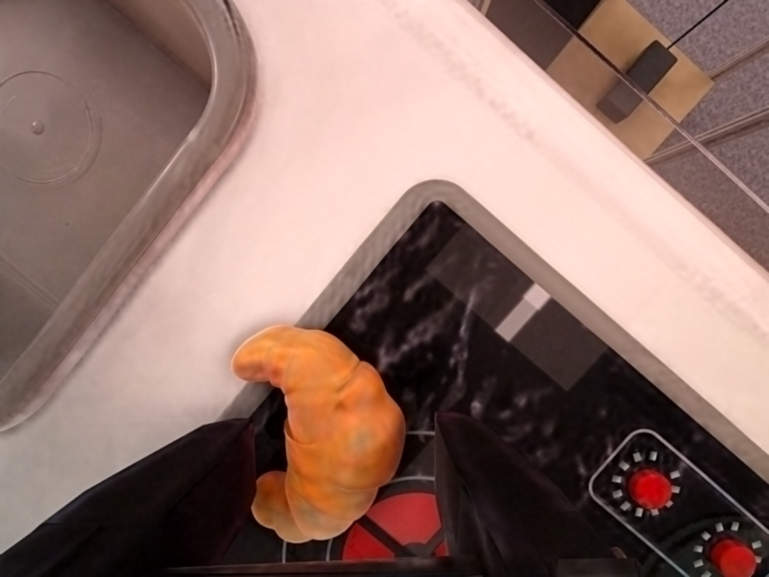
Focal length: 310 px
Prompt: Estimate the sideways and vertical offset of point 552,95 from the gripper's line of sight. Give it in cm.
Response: 6 cm right and 11 cm up.

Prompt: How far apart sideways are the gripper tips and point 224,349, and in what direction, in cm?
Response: 4 cm left.

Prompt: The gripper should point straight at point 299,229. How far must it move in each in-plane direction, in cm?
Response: 2 cm left and 6 cm up.

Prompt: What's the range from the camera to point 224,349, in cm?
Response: 10 cm.

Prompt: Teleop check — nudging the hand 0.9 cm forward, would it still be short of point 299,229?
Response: Yes.

